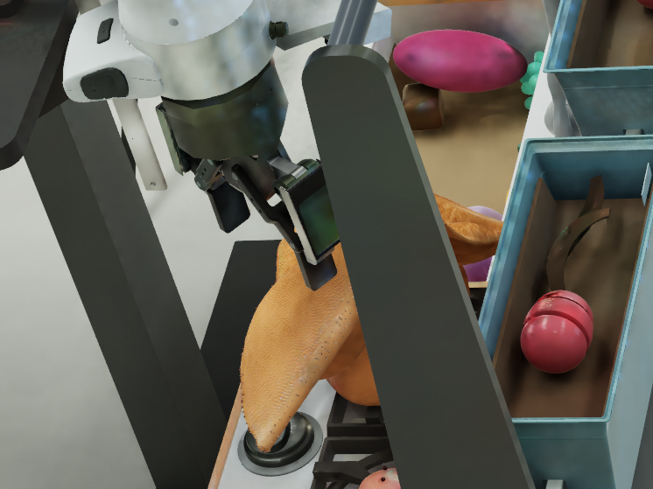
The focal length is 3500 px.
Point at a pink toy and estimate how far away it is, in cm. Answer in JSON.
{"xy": [491, 56], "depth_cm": 275.5}
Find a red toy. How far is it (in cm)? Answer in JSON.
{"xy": [563, 311], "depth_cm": 223.6}
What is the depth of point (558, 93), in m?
2.519
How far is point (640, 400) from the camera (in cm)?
229.4
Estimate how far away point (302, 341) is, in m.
2.308
